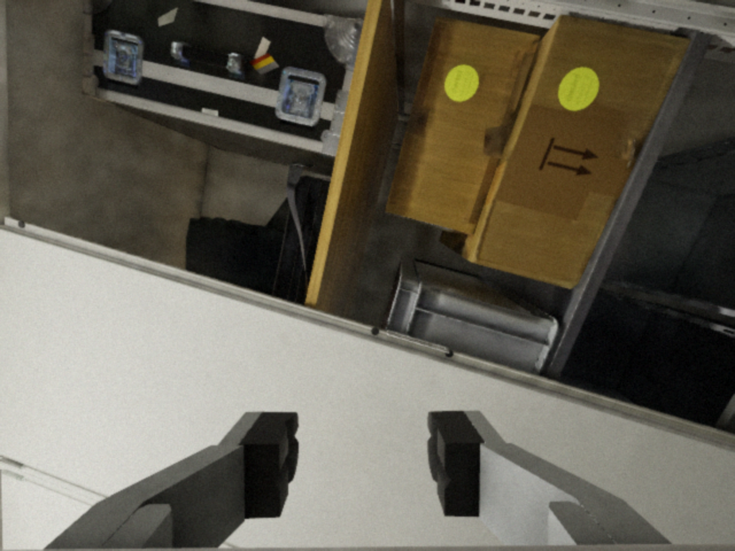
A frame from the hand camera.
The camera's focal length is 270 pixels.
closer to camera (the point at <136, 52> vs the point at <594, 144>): The point at <594, 144>.
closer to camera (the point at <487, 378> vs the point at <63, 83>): The point at <487, 378>.
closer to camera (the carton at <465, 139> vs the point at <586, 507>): The point at <586, 507>.
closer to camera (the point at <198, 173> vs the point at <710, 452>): The point at <710, 452>.
